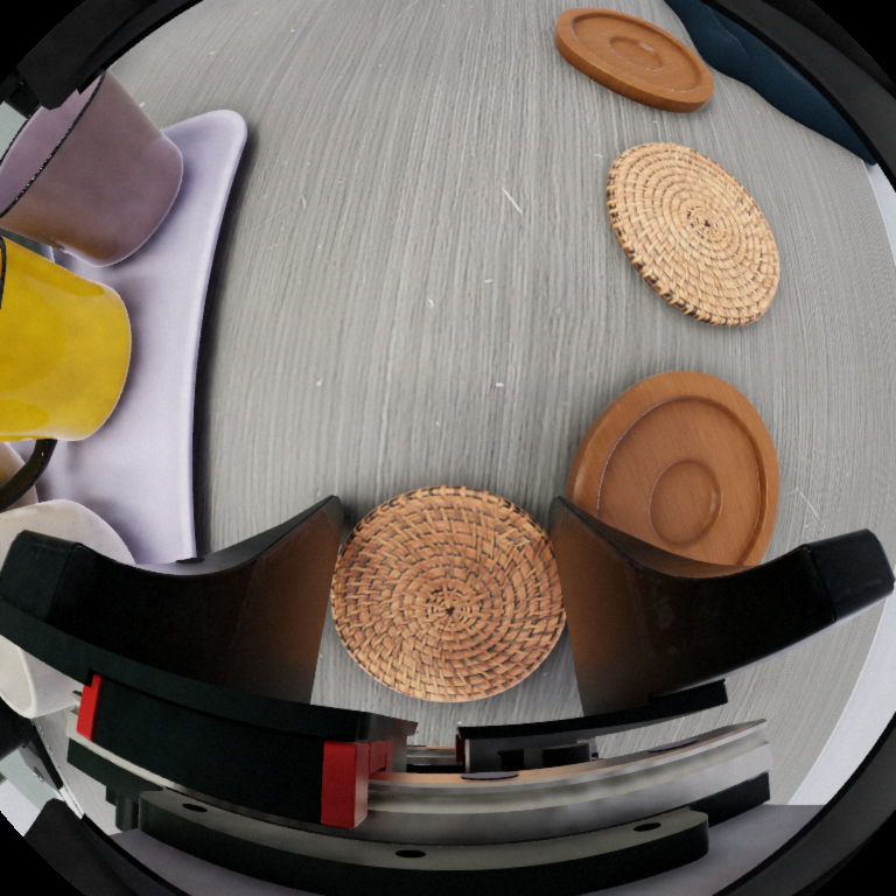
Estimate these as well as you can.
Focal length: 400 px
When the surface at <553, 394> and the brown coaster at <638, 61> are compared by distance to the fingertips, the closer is the surface at <553, 394>.
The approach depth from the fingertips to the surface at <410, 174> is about 111 mm.
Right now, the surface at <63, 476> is 218 mm from the gripper tips.
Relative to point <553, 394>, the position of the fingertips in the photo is lower.
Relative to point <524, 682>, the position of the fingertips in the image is higher.
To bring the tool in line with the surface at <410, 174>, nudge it left.
